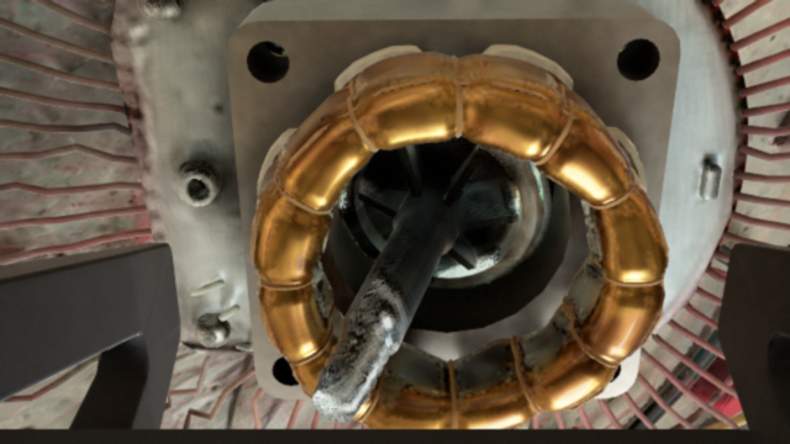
In gripper coordinates, the offset from the fingertips to the red wire fan guard @ x=203, y=169 is 39 millimeters left, 7 millimeters up and 29 millimeters forward.
The Euclidean distance from the gripper fingertips to the spot at x=477, y=278 is 24 millimeters.
Along the tool axis, the spot at x=710, y=379 sits beyond the tool tip by 33 millimeters.
The side offset from the fingertips to the spot at x=710, y=379 works out to 52 millimeters right.
The approach depth from the fingertips to the spot at x=479, y=336 is about 12 millimeters.
